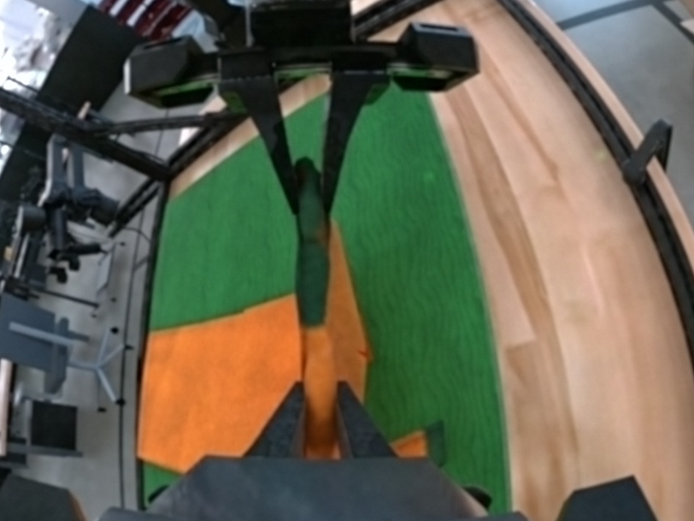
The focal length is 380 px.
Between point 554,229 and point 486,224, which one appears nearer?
point 554,229

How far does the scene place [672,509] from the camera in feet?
0.537

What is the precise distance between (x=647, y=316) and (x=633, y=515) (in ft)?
0.780

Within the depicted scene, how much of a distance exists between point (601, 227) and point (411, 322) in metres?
0.188

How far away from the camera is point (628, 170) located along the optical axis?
0.246 metres

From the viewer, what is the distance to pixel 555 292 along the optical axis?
0.929 ft

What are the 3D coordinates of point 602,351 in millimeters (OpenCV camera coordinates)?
(199, 62, 244)

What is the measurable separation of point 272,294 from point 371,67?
0.231 metres

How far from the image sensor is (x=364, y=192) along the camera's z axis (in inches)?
13.01

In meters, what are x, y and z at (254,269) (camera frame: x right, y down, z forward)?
(-0.094, 0.009, 0.380)

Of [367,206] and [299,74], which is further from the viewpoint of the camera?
[367,206]

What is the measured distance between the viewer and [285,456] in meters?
0.099

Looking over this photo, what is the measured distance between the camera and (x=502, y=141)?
14.15 inches

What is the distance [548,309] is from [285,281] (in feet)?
0.761

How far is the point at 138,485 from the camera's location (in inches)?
19.30

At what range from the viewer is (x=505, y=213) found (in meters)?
0.333

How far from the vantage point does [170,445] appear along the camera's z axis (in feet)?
1.171

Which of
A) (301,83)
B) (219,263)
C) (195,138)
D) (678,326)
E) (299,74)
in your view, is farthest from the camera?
(195,138)

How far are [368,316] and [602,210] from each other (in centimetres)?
22.4

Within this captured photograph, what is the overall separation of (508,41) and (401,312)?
0.376 meters

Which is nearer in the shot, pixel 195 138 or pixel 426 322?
pixel 426 322

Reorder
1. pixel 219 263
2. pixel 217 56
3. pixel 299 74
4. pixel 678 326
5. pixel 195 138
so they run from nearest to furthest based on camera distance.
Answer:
pixel 217 56, pixel 299 74, pixel 678 326, pixel 219 263, pixel 195 138

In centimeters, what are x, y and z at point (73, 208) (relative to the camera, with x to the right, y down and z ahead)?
(-66.8, -15.5, 77.8)
